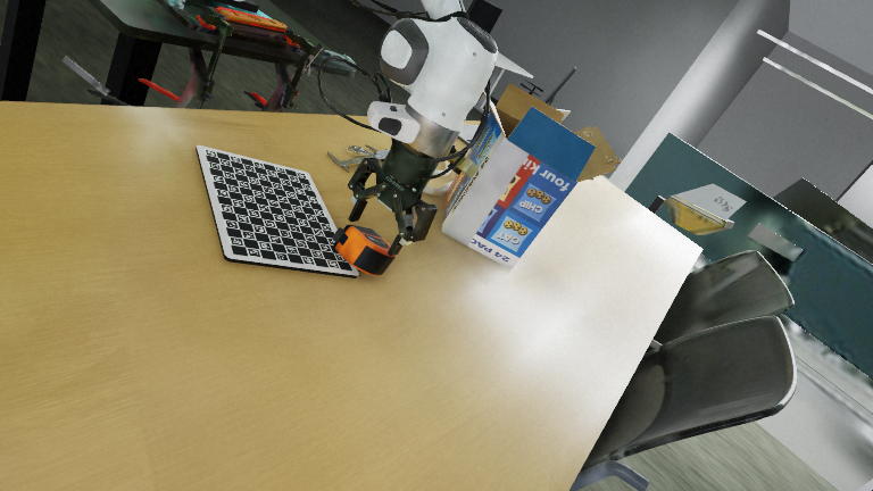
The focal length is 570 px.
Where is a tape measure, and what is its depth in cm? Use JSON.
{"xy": [352, 239], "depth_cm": 86.7}
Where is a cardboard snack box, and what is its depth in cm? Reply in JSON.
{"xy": [514, 160], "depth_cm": 109.1}
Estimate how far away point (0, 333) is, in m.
0.512
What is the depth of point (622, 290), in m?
1.427
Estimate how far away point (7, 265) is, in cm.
57.5
